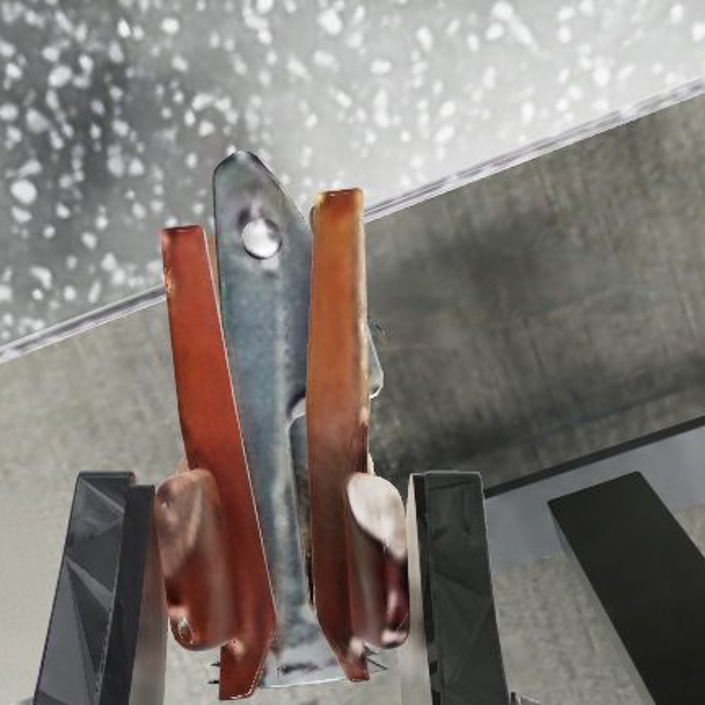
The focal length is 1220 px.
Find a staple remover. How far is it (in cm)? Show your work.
Pixel: (294, 328)
Opposite edges: (247, 151), (294, 686)
Size in pixels = √((294 - 247)² + (686 - 151)²) = 537 px
Actual size ≈ 5.7 cm
Distance from the camera = focal length · actual size / size in pixels = 1220 · 5.7 / 537 = 12.9 cm
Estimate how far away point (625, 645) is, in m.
0.803
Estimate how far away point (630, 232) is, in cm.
105.0
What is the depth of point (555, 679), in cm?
118.3
